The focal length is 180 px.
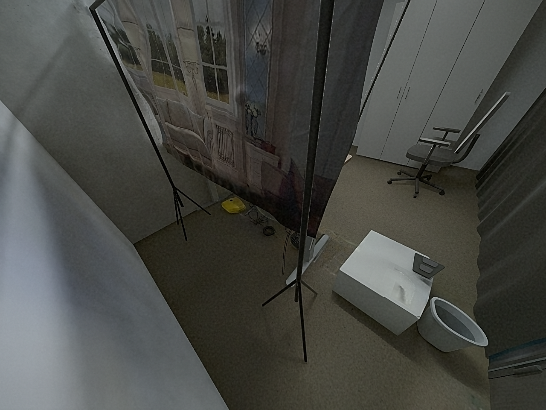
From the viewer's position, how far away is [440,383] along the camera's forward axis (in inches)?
38.15

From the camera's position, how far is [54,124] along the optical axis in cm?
115.2

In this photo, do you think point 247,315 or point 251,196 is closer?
point 251,196

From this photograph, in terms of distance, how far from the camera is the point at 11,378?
20.9cm

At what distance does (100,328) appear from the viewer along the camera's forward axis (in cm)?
42.3

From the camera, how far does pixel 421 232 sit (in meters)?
1.804

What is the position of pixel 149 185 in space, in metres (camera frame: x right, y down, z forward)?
(-1.191, -0.188, 1.713)

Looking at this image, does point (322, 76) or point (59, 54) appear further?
point (59, 54)

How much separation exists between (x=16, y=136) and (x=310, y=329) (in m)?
1.880

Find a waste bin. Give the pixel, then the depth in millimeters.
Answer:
(442, 318), 1083 millimeters

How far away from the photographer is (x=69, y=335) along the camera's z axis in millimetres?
325

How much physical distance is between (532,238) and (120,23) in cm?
286.5

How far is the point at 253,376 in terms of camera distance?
1017 mm

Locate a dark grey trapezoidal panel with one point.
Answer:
[425,268]

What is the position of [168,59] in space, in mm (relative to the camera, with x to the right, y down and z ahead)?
(-575, -797, 971)

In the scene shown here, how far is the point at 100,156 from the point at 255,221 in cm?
142.3

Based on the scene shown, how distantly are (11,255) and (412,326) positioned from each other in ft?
5.898

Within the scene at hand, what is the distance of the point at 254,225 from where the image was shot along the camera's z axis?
196.7 centimetres

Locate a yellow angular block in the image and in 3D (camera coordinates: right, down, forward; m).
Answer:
(228,204), at (-0.543, -0.003, 2.156)

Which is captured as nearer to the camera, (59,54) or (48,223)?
(48,223)
